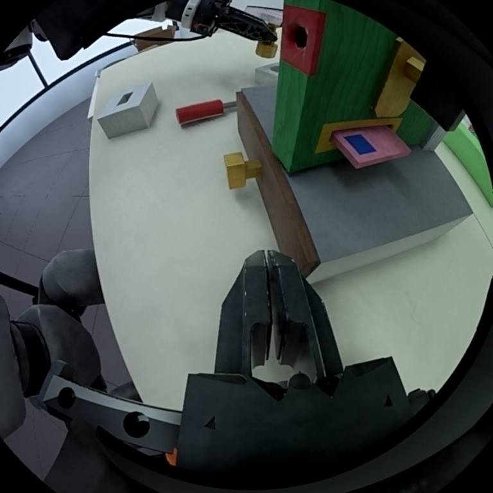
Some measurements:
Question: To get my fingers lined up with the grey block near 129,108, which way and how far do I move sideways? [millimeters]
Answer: Left by 136 mm.

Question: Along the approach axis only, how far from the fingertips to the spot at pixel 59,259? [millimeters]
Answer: Roughly 99 mm.

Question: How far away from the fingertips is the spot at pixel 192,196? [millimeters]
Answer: Roughly 87 mm.

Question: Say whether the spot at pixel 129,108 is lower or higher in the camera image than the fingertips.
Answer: Higher.

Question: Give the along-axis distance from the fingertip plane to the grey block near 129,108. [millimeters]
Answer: Roughly 135 mm.

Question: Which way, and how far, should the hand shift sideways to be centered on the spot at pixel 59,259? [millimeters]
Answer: Left by 297 mm.

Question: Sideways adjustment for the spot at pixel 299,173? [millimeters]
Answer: Right by 18 mm.

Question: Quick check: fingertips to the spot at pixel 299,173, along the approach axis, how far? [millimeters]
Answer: Roughly 22 mm.

